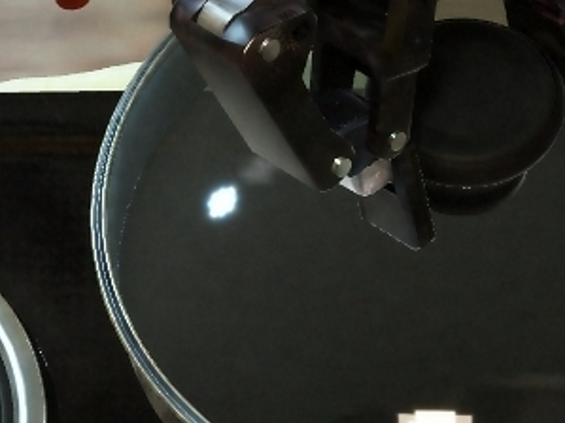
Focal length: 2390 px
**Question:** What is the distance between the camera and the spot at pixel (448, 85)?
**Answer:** Roughly 62.7 cm.

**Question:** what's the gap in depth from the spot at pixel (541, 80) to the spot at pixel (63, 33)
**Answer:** Estimated 142.5 cm.

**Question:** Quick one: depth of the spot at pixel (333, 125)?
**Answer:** It's about 59.0 cm away.

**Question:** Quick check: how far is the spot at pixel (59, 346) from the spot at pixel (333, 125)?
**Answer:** About 25.0 cm apart.

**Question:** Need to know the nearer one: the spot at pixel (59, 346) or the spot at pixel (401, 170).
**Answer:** Going with the spot at pixel (401, 170).

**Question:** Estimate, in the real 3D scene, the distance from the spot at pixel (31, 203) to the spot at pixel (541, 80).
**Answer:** About 27.2 cm apart.

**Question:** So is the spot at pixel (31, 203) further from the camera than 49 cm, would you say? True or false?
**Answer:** True

